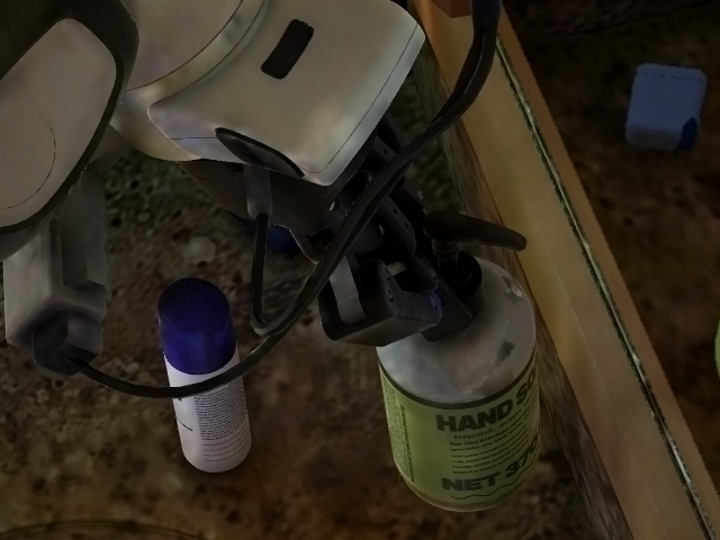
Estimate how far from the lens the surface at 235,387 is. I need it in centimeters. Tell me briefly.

Close to 117 cm.

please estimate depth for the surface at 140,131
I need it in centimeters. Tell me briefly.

Estimated at 83 cm.

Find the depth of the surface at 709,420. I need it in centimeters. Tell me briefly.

Looks like 97 cm.

